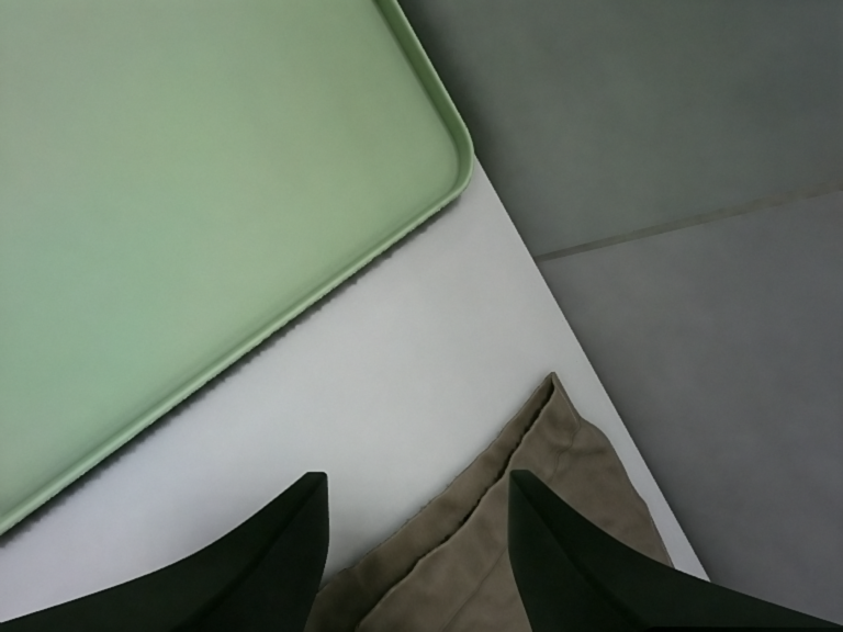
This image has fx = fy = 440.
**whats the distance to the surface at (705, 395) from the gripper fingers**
about 11.1 inches

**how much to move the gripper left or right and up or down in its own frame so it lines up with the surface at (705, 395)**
8.0 inches to the right / 1.5 inches down

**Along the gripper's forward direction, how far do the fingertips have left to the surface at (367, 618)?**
about 3.5 inches

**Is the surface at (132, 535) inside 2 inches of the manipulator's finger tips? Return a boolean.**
false

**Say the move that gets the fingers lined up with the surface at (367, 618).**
1.0 inches to the left / 4.8 inches down

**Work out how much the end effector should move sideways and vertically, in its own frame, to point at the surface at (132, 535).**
4.8 inches to the left / 2.2 inches down

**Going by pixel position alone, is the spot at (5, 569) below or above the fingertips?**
below

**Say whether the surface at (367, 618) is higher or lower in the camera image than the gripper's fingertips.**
lower

